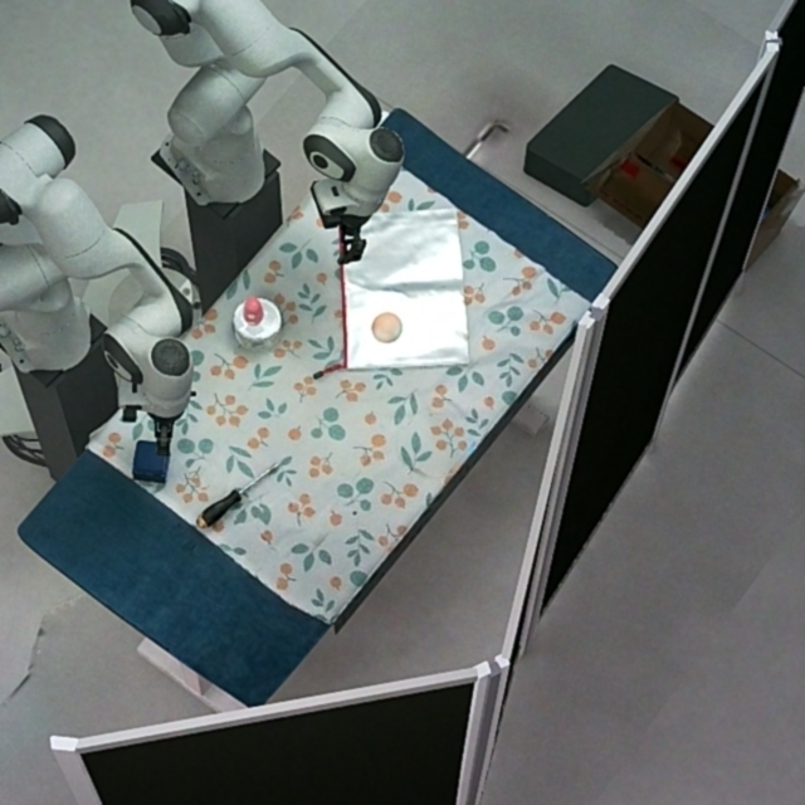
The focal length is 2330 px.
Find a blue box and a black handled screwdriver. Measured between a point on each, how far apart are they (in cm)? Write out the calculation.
Blue box: pixel (145, 457), depth ≈ 443.0 cm
Black handled screwdriver: pixel (209, 512), depth ≈ 441.8 cm
Gap across the image ≈ 16.1 cm
Depth gap = 443.0 - 441.8 = 1.2 cm
Straight-line distance = sqrt(gap across the image^2 + depth gap^2) = sqrt(16.1^2 + 1.2^2) = 16.1 cm
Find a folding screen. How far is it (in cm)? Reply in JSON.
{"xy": [668, 286], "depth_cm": 407.5}
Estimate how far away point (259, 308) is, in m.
4.49
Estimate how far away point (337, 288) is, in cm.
464.3
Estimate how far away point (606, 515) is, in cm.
518.5
